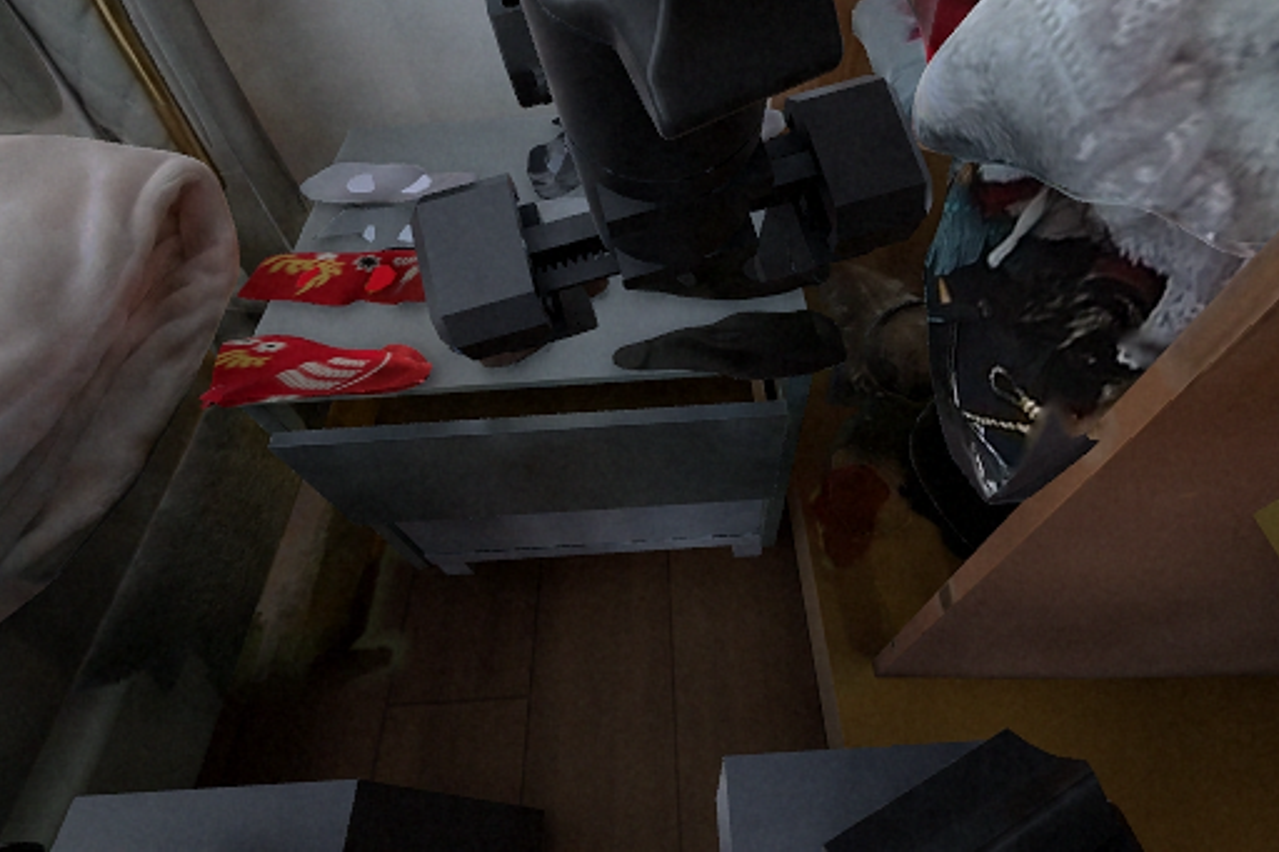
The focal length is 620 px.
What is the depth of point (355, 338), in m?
0.469
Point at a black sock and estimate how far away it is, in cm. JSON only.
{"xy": [768, 358], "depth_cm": 43.5}
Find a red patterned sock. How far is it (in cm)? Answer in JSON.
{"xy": [338, 371], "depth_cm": 44.0}
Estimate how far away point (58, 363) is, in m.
0.366
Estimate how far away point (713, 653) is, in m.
0.726
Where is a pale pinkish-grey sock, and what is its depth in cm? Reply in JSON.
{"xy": [353, 178], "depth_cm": 58.0}
